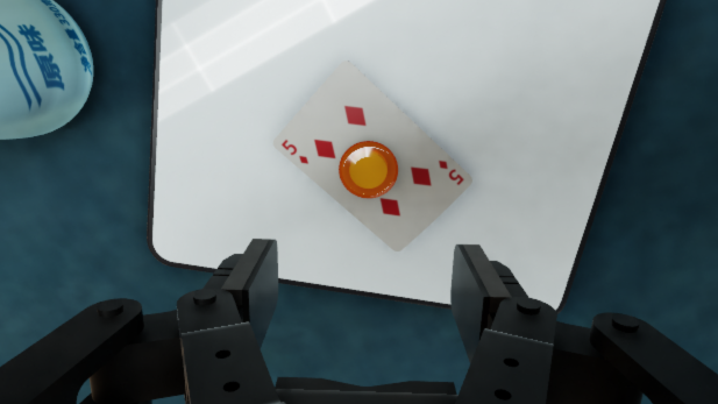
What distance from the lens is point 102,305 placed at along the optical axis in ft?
0.35

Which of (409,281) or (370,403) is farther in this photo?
(409,281)

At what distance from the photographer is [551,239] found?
0.27 metres

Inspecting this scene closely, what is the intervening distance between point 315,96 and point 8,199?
0.18 m

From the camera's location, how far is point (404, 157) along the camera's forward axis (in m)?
0.25

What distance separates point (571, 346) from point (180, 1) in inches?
8.55

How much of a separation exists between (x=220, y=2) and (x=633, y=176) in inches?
8.66

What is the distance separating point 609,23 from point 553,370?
0.19 m

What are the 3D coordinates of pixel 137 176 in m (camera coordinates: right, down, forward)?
(-0.115, -0.013, 0.267)

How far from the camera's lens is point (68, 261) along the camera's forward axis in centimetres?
28.3

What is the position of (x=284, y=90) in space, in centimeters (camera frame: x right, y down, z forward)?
(-3.6, -5.4, 24.7)

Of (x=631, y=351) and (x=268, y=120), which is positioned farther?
(x=268, y=120)

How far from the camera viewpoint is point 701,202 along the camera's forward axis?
0.876ft

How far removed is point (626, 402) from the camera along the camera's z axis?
0.345 ft

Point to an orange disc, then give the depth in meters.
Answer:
(369,165), 0.245 meters

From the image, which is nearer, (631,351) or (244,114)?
(631,351)

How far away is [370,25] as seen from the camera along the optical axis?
23.7cm

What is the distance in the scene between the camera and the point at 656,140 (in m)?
0.26
